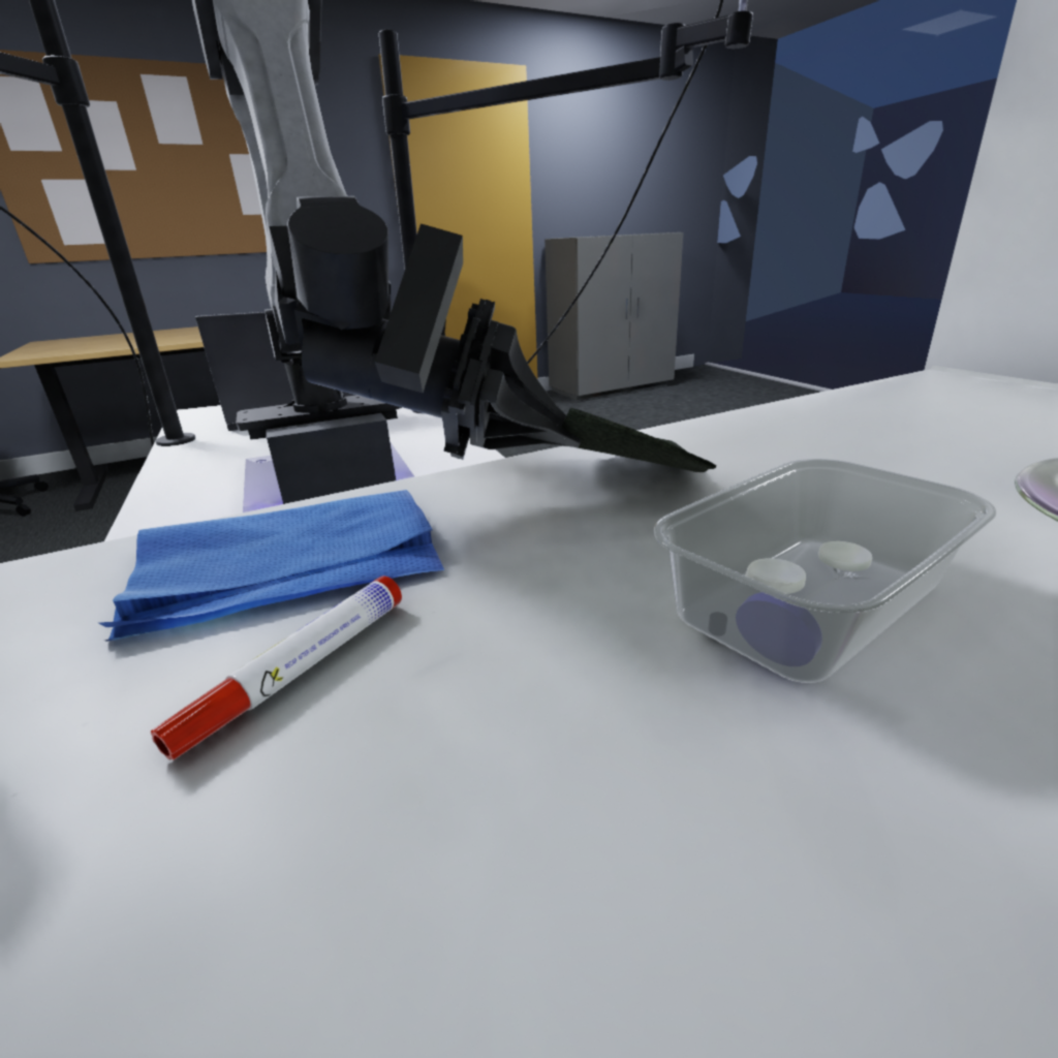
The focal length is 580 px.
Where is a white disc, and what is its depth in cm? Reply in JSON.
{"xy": [838, 552], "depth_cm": 36.1}
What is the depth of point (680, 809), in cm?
21.5
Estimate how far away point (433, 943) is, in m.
0.177
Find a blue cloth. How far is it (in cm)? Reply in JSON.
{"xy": [261, 568], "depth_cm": 37.8}
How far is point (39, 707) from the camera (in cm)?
28.0
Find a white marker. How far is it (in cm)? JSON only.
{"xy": [303, 646], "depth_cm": 28.6}
